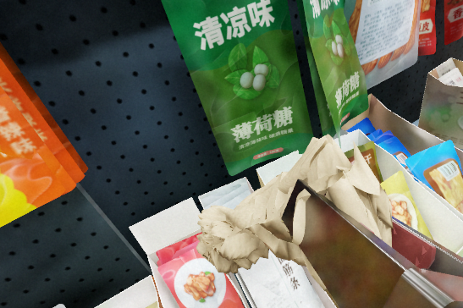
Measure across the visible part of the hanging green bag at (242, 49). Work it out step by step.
Real size ≈ 13.0 cm
Edges: (187, 67), (292, 34)
Size in the image = √((292 - 187)² + (67 - 34)²) = 110 px
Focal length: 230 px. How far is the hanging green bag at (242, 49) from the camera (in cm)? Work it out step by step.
Depth = focal length · real size / size in the image = 230 · 13.0 / 110 = 27.2 cm
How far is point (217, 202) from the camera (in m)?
0.343
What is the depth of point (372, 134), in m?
0.428
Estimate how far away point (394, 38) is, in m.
0.331
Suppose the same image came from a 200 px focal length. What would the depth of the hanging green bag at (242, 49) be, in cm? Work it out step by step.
Depth = focal length · real size / size in the image = 200 · 13.0 / 110 = 23.6 cm
